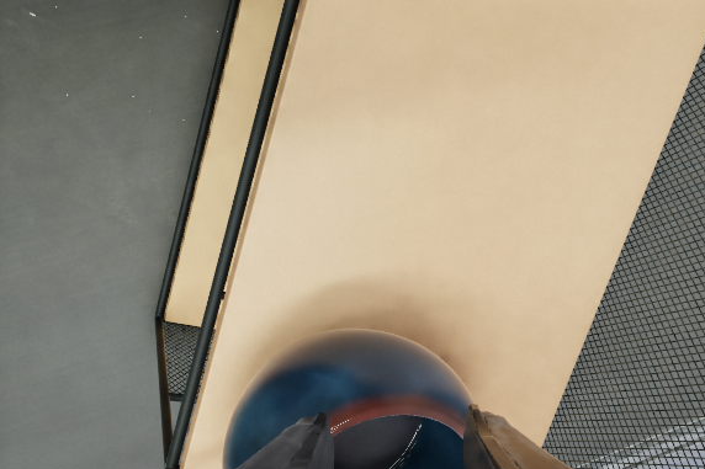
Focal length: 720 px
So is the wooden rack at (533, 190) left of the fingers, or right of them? right
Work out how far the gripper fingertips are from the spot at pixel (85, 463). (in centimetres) 38.3 centimetres
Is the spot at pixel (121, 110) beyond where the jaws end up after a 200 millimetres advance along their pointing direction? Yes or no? yes
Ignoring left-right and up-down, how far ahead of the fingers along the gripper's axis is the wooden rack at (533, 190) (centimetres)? 15.3 centimetres
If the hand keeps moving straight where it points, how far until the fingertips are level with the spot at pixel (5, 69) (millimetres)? 260 millimetres
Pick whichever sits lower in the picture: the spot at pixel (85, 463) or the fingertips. the spot at pixel (85, 463)
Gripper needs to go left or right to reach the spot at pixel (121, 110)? left
